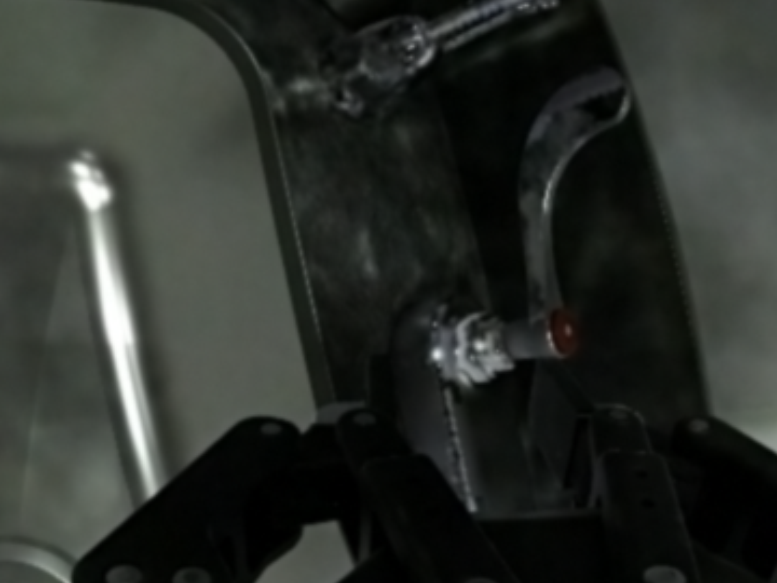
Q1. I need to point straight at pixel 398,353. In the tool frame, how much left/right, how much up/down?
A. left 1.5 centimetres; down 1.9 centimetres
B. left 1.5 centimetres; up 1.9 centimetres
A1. A.

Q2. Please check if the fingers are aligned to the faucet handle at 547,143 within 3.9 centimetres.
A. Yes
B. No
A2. B.

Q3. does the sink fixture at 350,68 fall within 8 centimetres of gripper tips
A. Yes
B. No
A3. B.

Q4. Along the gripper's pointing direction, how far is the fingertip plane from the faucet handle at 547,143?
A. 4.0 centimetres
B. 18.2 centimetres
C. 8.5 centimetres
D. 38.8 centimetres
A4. C.

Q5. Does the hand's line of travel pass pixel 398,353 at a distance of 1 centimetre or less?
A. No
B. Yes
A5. A.

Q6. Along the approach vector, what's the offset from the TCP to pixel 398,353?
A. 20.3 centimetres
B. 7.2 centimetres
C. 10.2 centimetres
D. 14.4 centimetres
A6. B.

